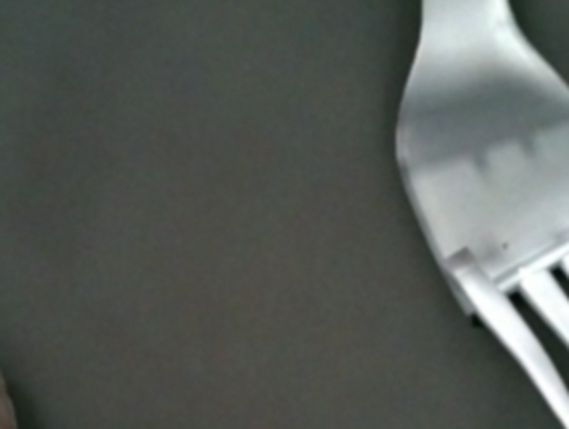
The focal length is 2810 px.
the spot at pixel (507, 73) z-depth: 33 cm.
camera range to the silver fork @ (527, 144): 33 cm.
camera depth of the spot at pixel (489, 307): 32 cm.
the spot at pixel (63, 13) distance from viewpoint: 34 cm.
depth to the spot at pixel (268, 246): 33 cm.
